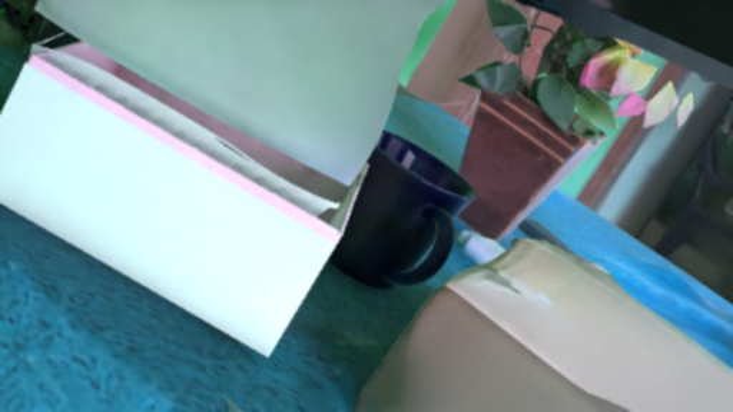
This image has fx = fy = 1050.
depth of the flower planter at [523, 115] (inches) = 41.9
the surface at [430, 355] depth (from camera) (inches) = 22.5
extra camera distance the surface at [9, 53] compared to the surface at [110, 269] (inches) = 9.3
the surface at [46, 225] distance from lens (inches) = 23.5
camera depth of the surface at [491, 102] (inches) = 42.5
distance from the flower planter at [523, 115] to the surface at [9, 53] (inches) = 19.7
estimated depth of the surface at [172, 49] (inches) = 21.7
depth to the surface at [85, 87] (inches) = 22.6
